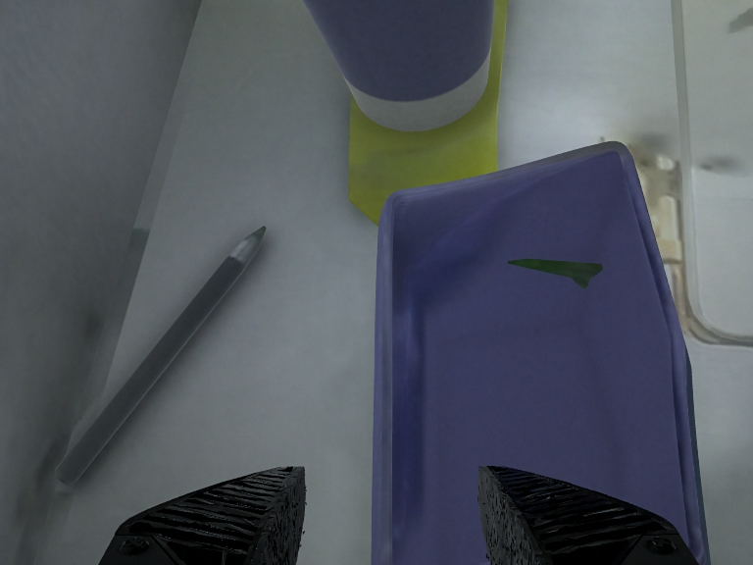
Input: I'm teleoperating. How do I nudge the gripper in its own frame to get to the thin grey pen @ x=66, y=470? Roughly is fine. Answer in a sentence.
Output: In the end effector's own frame, reaching the thin grey pen @ x=66, y=470 takes a move of 5 inches left, 2 inches down and 4 inches forward.
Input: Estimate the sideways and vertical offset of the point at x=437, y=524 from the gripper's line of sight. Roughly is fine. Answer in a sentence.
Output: Go 1 inch right and 2 inches down.
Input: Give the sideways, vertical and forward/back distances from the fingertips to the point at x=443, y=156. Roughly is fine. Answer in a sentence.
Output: Move 1 inch right, 3 inches up and 7 inches forward.
